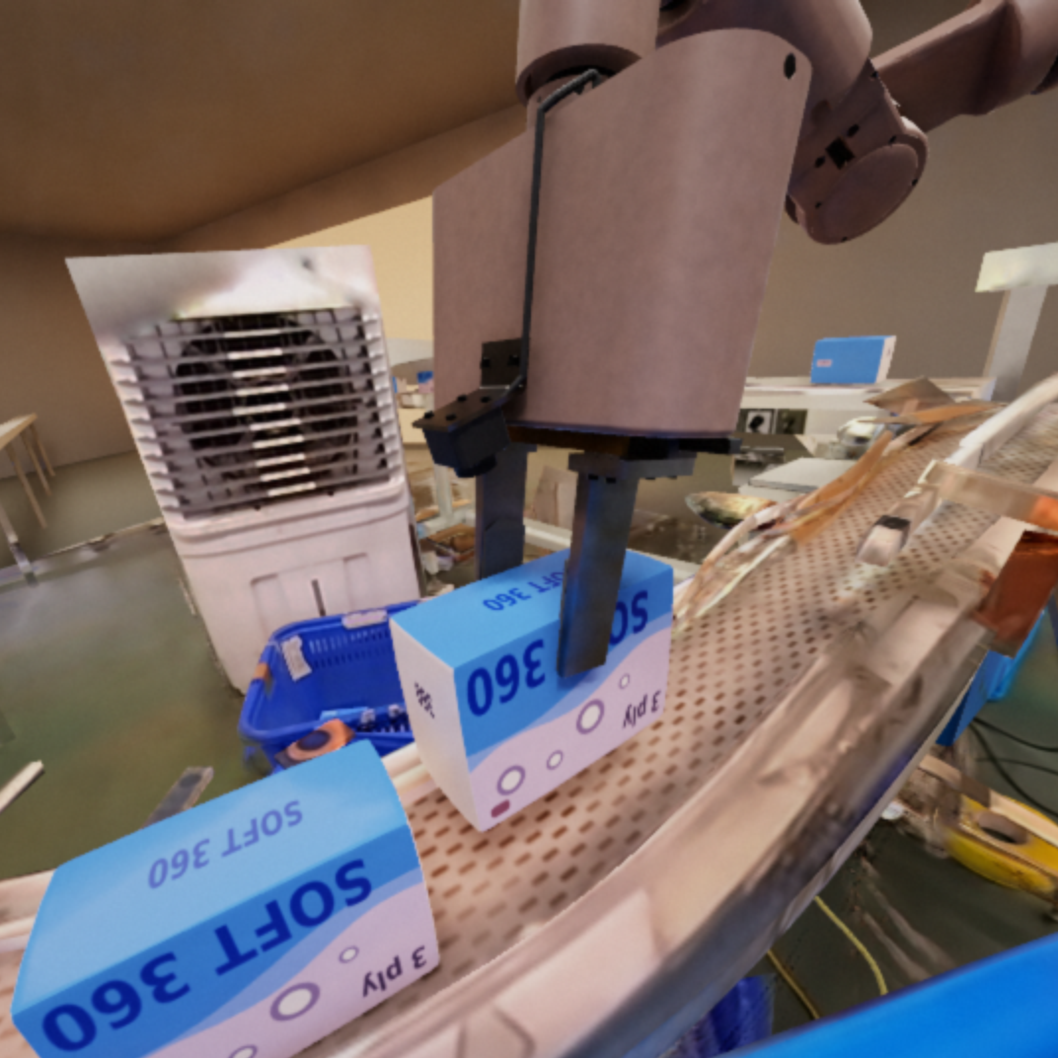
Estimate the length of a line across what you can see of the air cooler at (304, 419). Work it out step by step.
Physical size ≈ 68.8 cm
Endpoints: (150, 479), (392, 386)
Size in pixels = √((392 - 150)² + (479 - 386)²) = 259 px
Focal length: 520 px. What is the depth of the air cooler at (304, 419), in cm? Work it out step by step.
Depth = focal length × physical size / size in pixels = 520 × 68.8 / 259 = 138.1 cm
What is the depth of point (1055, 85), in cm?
32.0
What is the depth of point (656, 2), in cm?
16.7
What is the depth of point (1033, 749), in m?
1.226
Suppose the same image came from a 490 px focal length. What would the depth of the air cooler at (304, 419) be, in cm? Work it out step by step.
Depth = focal length × physical size / size in pixels = 490 × 68.8 / 259 = 130.2 cm
